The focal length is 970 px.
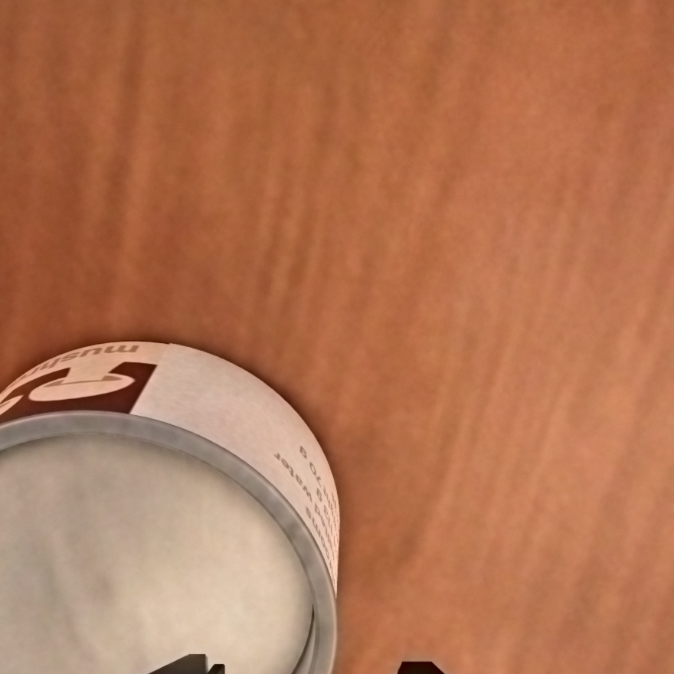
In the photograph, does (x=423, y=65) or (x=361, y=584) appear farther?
(x=361, y=584)

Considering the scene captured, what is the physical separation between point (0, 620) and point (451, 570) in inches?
2.96

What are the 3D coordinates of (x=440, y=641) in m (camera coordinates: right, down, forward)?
(0.019, 0.056, 0.176)

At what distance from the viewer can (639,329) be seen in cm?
15.6

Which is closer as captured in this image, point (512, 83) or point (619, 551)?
point (512, 83)

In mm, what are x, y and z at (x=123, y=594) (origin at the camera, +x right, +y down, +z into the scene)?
(-32, 39, 146)

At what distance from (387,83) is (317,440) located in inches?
2.33

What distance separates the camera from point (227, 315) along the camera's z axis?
157mm

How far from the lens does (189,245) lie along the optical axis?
0.153 metres

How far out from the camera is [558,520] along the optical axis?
6.60 inches

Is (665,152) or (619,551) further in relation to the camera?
(619,551)

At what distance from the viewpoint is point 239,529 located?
5.60 inches

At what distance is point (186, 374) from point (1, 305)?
1.35 inches

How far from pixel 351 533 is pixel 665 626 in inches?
2.39

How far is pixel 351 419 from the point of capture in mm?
162

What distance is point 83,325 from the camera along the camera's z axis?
15.8 centimetres

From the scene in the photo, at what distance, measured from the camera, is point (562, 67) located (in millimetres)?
143

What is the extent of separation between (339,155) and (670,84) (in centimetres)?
5.0

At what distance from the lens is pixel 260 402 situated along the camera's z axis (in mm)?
152

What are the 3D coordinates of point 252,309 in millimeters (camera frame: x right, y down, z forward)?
(-14, -4, 157)
